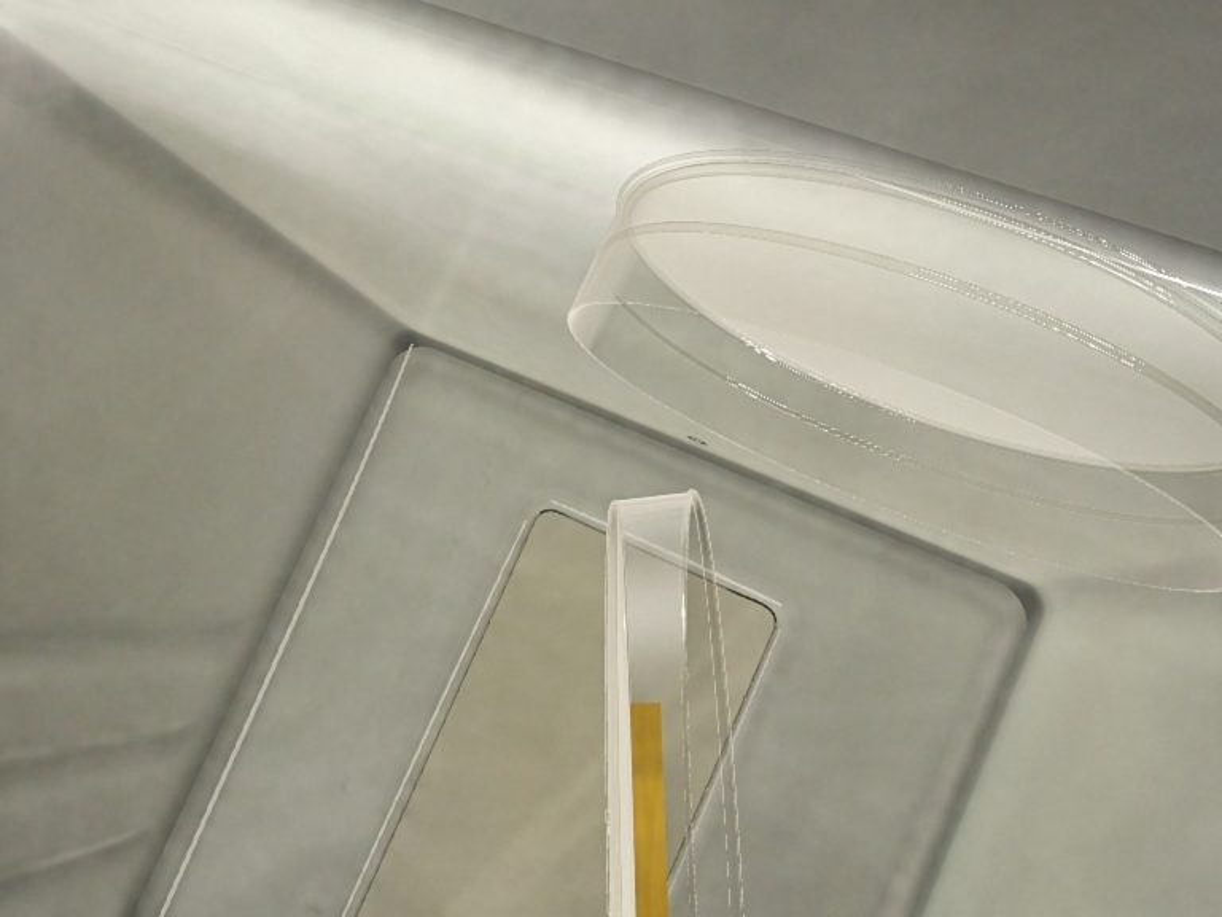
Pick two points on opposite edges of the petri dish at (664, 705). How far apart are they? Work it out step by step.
Real size ≈ 1.2 cm
Endpoints: (604, 708), (728, 702)
Size in pixels = √((728 − 604)² + (708 − 702)²) = 124 px
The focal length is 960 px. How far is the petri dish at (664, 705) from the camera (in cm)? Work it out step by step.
Distance = focal length × real size ÷ size in pixels = 960 × 1.2 ÷ 124 = 9.3 cm
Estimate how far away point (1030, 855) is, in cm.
23.8
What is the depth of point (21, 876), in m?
0.311
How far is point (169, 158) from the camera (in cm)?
24.1
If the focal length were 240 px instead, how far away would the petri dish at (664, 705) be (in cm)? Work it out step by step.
Distance = focal length × real size ÷ size in pixels = 240 × 1.2 ÷ 124 = 2.3 cm
